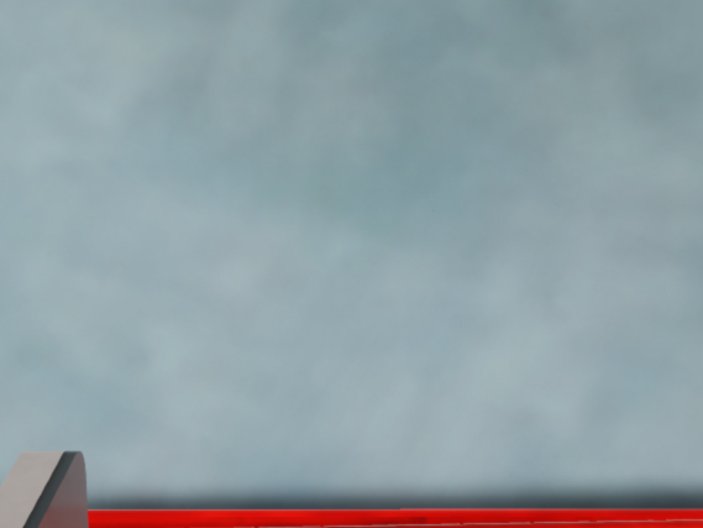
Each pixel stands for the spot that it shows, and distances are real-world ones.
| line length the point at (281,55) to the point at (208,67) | 1.3 cm. |
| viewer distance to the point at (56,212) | 26.7 cm. |
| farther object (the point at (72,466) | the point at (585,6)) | The point at (585,6). |
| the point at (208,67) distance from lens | 26.0 cm. |
